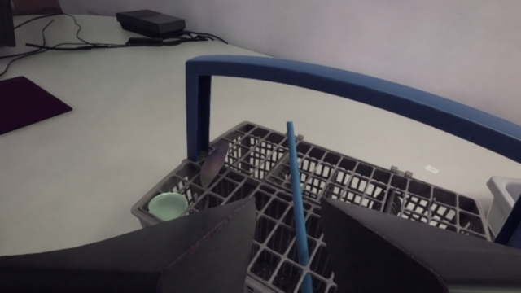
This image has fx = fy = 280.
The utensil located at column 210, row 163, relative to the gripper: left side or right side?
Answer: The answer is left.
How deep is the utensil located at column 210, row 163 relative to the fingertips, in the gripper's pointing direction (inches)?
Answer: I'd say 3.4 inches.
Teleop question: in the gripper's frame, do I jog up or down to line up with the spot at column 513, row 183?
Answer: Move the gripper down.
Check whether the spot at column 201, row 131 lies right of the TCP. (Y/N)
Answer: N.
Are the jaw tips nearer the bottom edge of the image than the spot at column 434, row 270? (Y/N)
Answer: N.
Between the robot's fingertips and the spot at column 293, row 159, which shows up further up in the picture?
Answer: In the picture, the spot at column 293, row 159 appears further up.
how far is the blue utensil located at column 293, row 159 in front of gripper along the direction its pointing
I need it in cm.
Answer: Still 5.0 centimetres.
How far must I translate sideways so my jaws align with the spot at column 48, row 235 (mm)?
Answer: It's 260 millimetres left.
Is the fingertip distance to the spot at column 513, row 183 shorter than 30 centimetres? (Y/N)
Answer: N.
